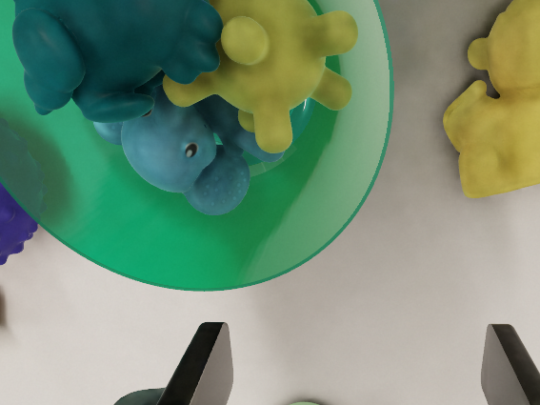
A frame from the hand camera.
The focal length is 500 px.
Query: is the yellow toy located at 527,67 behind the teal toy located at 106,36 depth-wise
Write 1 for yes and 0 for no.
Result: 1
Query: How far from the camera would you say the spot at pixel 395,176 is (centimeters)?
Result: ~26.3 centimeters.
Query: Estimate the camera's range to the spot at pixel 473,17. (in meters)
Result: ~0.233 meters.
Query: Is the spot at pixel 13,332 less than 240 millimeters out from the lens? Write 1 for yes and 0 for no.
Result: 0
